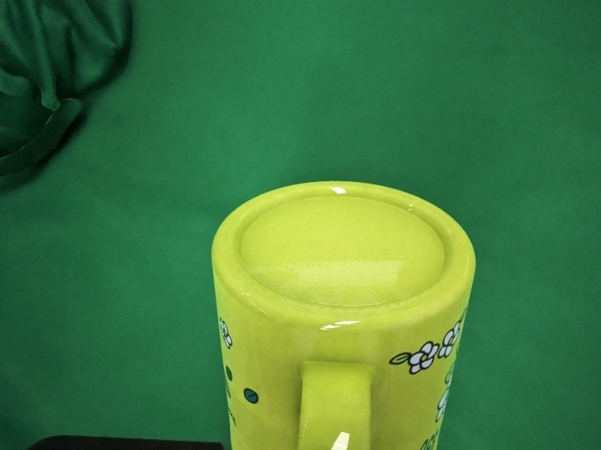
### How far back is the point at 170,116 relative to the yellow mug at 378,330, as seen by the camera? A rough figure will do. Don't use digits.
fifteen centimetres

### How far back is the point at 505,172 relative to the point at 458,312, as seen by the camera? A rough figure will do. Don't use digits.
twelve centimetres

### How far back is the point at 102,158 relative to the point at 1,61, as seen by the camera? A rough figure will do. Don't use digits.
four centimetres

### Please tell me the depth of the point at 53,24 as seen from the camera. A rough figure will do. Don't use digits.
twenty-six centimetres

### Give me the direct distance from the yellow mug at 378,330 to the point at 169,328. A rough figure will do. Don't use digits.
sixteen centimetres

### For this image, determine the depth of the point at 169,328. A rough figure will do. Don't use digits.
twenty-five centimetres

